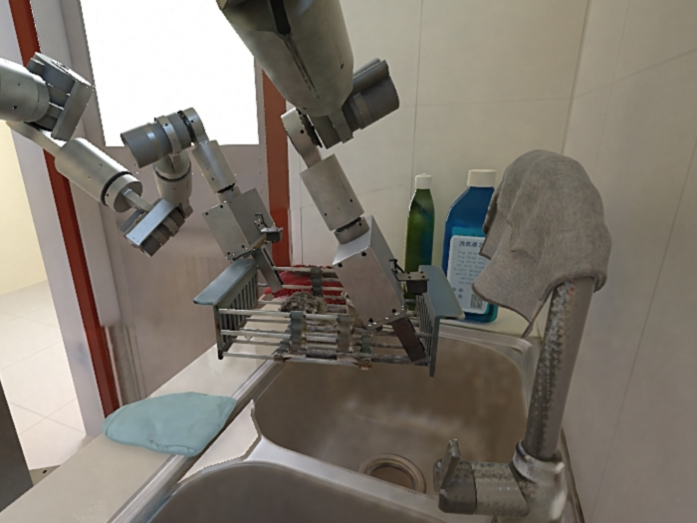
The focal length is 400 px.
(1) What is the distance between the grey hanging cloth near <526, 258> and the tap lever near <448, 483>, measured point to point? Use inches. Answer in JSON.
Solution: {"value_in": 7.5}
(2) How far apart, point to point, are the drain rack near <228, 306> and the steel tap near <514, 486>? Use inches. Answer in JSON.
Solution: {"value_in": 15.6}
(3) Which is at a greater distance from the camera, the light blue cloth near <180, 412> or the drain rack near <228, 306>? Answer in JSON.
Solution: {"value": "drain rack"}
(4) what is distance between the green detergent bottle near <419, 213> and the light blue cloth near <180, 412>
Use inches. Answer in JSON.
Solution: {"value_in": 20.3}
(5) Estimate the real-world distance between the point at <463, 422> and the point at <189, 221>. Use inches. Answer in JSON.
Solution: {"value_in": 35.2}
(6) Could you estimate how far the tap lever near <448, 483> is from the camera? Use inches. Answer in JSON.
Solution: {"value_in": 12.9}
